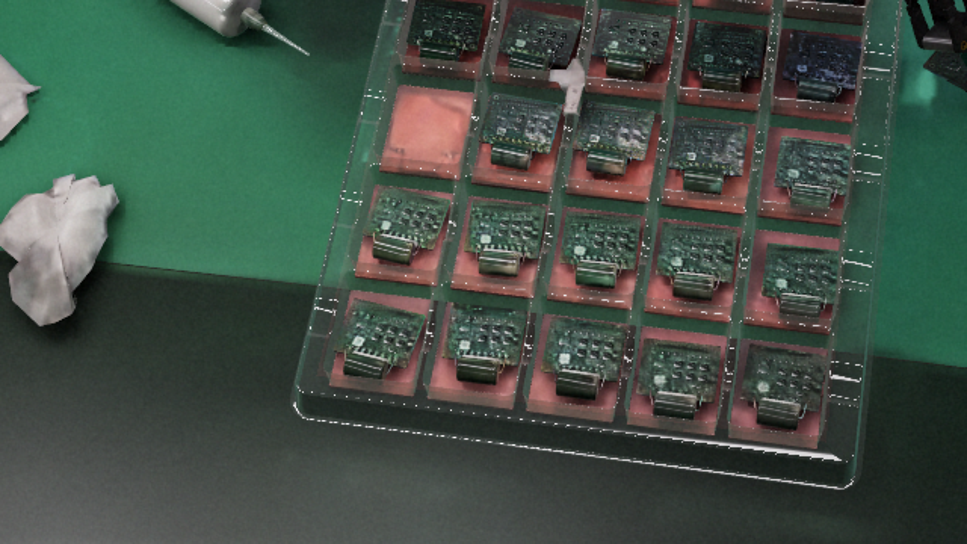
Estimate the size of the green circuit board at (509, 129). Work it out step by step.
Actual span ≈ 5.2 cm
Edge pixels: (483, 122), (552, 141)
Span in the image = √((552 - 483)² + (141 - 122)²) = 72 px
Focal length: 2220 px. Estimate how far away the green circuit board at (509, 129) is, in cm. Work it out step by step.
Distance from the camera = focal length × actual span / span in the image = 2220 × 5.2 / 72 = 160.3 cm
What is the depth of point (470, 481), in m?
1.448
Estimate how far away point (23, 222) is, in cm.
153.9
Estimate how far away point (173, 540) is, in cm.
143.8
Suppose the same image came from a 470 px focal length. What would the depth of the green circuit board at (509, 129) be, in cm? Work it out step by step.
Distance from the camera = focal length × actual span / span in the image = 470 × 5.2 / 72 = 33.9 cm
